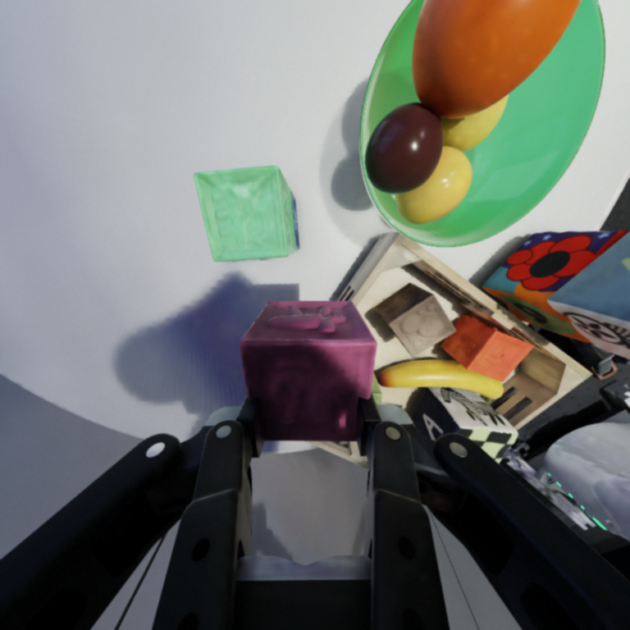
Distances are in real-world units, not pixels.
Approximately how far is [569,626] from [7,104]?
1.546 ft

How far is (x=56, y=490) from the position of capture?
1.430 feet

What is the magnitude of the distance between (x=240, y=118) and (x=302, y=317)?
0.228 m

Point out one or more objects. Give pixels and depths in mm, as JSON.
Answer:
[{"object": "magenta block", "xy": [301, 402], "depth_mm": 87}, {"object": "dark round fruit", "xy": [417, 152], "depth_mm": 130}, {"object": "brown block", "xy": [419, 326], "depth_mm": 216}, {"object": "orange block", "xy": [497, 349], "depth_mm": 226}]

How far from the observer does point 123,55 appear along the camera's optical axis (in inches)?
7.11

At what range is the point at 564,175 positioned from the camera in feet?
0.695

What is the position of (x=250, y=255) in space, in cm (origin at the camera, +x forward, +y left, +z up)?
(14.0, 4.5, 4.2)

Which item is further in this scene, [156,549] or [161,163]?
[156,549]

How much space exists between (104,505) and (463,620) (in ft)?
5.732

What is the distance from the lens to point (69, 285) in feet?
0.837

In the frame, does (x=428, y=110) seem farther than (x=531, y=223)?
No

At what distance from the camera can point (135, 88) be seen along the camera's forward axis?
18.8 cm

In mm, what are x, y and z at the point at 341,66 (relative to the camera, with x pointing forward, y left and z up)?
(183, -24, 228)

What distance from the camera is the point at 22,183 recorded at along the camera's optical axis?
21.6cm

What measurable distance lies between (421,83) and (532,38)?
0.155ft

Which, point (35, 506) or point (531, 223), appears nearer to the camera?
point (531, 223)

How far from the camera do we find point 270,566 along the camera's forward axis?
0.043 meters

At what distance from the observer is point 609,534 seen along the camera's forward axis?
0.526 metres
